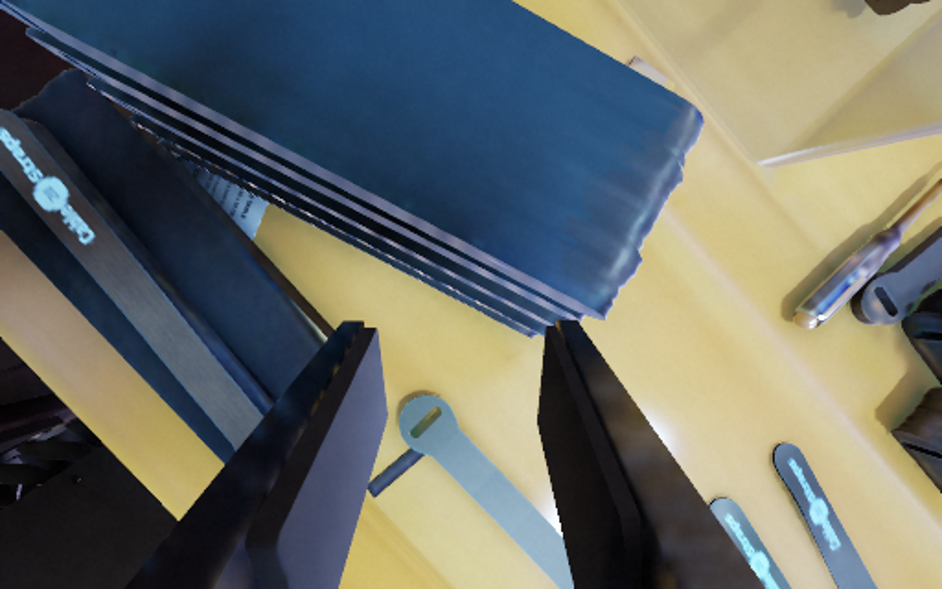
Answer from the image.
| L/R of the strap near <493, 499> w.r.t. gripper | Right. |
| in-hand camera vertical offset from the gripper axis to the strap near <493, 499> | 130 millimeters down. |
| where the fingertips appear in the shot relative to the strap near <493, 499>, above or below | Above. |
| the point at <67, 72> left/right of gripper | Left. |
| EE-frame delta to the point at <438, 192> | 7 millimeters left, then 31 millimeters up, then 41 millimeters forward. |
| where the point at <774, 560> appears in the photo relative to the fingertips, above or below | Below. |
